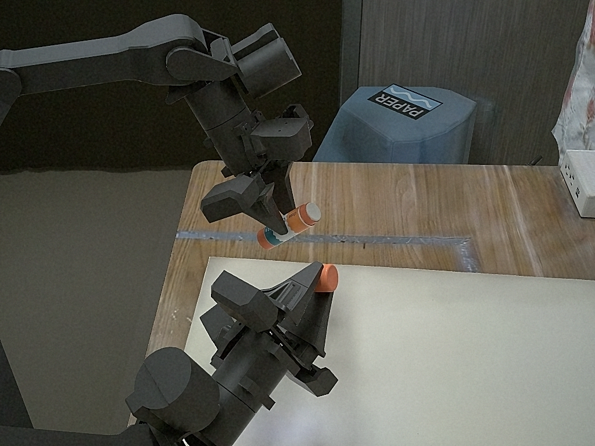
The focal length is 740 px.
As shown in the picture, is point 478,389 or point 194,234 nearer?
point 478,389

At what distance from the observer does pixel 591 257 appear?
1147 millimetres

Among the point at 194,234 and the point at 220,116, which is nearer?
the point at 220,116

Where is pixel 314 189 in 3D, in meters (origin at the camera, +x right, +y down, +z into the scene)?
(0.030, -0.058, 1.291)

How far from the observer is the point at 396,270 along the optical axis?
110.7cm

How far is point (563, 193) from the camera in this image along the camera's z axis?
1278 millimetres

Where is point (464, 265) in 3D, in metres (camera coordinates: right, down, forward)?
(0.256, 0.066, 1.134)

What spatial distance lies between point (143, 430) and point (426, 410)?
1.225ft

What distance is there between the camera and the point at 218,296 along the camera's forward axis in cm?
68.1

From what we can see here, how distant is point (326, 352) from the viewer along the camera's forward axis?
0.983 m

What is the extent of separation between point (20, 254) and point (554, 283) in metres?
1.915

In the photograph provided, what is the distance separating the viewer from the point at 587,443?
871 millimetres

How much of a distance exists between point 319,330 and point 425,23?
1977 mm

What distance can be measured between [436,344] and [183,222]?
46.8 centimetres

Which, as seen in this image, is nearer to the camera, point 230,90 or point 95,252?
point 230,90

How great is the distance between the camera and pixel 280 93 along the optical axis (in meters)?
2.632

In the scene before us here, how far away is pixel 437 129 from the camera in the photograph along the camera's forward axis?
235.0cm
